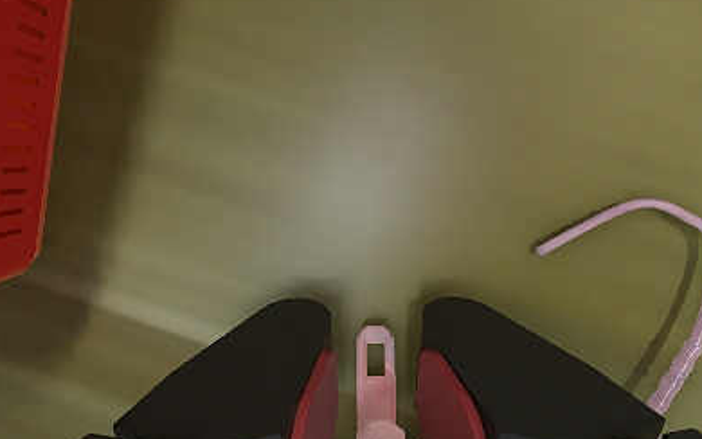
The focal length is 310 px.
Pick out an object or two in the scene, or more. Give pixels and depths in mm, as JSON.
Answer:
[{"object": "pink hanger", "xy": [674, 387], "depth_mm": 113}, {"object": "pink clothespin", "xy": [378, 414], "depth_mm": 118}]

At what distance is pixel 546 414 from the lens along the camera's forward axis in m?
0.067

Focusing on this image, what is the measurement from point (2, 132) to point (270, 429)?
0.124 metres

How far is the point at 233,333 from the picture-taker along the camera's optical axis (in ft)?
0.302

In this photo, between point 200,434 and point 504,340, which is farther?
point 504,340

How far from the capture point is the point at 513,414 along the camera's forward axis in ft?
0.220

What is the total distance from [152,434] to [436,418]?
6.8 centimetres

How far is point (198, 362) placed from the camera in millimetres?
82

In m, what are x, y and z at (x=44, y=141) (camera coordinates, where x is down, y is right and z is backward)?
(-0.029, -0.112, -0.115)

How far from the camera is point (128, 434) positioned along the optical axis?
2.58 inches

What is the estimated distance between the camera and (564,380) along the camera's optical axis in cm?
7.5

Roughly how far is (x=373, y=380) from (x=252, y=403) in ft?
0.199

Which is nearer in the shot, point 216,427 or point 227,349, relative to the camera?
point 216,427

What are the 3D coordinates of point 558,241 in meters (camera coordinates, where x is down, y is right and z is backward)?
(0.008, 0.078, -0.118)

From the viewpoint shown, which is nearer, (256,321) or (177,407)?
(177,407)

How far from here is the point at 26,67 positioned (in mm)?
103

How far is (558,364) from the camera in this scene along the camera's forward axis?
0.262 ft

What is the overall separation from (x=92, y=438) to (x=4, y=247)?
9.4 centimetres
